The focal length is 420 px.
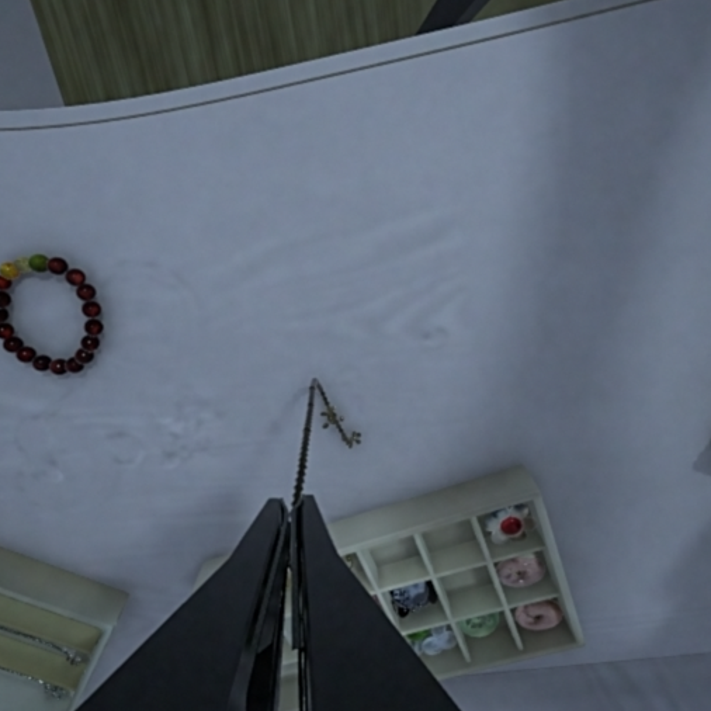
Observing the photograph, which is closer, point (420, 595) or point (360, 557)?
point (360, 557)

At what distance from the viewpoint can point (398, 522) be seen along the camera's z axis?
283 mm

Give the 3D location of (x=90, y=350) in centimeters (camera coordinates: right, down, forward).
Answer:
(-15.5, -0.4, 23.2)

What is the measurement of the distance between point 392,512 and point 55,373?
22.6 centimetres

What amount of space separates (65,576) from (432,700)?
1.147 feet

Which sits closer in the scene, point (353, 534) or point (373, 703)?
point (373, 703)

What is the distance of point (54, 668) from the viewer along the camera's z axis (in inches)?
12.93

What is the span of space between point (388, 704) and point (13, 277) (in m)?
0.264

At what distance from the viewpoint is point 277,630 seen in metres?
0.110

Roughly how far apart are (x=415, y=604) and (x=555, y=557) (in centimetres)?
9.9

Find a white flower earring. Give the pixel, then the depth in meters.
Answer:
(516, 520), 0.289 meters

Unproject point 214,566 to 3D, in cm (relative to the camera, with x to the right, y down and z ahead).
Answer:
(-10.1, 14.4, 30.3)

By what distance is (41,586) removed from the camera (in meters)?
0.292

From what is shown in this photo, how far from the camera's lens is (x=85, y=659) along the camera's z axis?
0.341 m

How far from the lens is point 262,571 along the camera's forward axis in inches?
3.38

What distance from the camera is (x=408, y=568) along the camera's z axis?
0.307 metres

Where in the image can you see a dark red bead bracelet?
(7, 271)

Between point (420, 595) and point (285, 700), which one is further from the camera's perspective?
point (285, 700)

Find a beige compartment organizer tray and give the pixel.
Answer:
[464, 562]

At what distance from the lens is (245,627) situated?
0.070m
